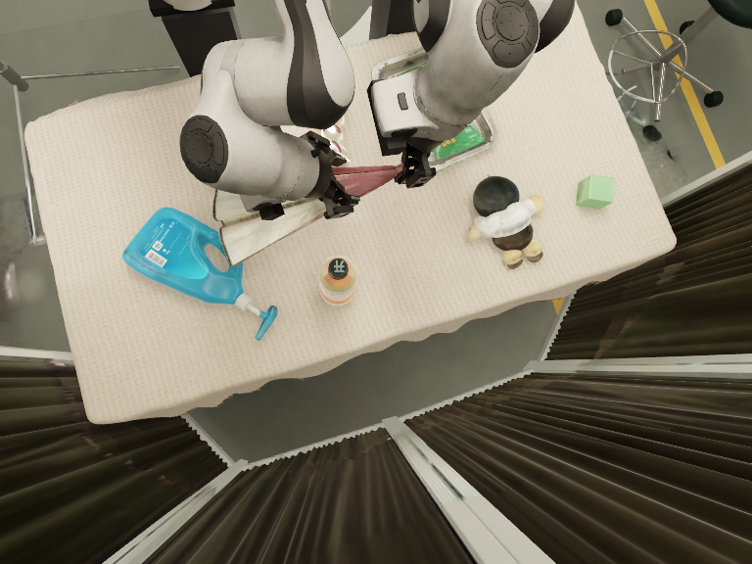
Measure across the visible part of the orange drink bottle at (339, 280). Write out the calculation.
Actual size ≈ 5.9 cm
Edges: (319, 280), (356, 280)
Apparent size = 356 − 319 = 37 px
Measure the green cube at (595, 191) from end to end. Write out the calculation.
Actual size ≈ 7.0 cm
Edges: (593, 208), (598, 175)
Apparent size = √((598 − 593)² + (208 − 175)²) = 33 px
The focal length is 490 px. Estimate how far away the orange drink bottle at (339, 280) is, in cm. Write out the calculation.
Depth = focal length × actual size ÷ apparent size = 490 × 5.9 ÷ 37 = 78.1 cm
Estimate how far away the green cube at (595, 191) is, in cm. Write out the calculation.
Depth = focal length × actual size ÷ apparent size = 490 × 7.0 ÷ 33 = 103.9 cm
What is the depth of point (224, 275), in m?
0.88
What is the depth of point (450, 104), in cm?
54.0
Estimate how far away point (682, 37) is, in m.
1.67
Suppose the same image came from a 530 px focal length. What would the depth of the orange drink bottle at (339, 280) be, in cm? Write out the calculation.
Depth = focal length × actual size ÷ apparent size = 530 × 5.9 ÷ 37 = 84.5 cm
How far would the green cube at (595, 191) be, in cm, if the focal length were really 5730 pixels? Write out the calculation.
Depth = focal length × actual size ÷ apparent size = 5730 × 7.0 ÷ 33 = 1215.5 cm
